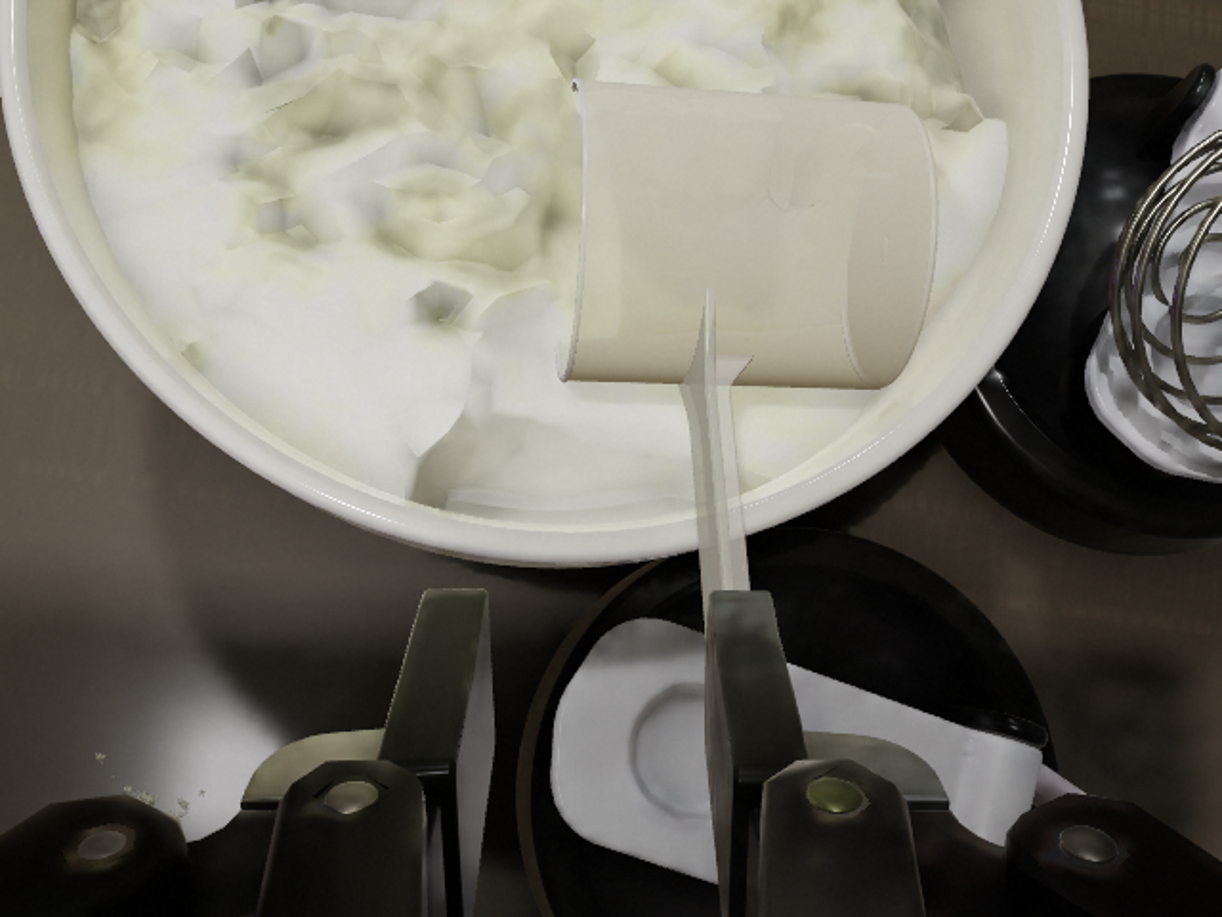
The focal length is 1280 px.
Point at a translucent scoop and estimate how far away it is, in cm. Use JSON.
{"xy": [827, 222], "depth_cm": 17.6}
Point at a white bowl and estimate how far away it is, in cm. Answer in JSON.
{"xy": [31, 94], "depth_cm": 18.2}
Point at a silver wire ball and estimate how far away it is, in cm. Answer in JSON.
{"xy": [1175, 195], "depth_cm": 18.4}
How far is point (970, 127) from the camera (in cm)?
21.6
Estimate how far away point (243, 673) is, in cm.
23.5
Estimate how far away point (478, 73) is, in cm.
19.6
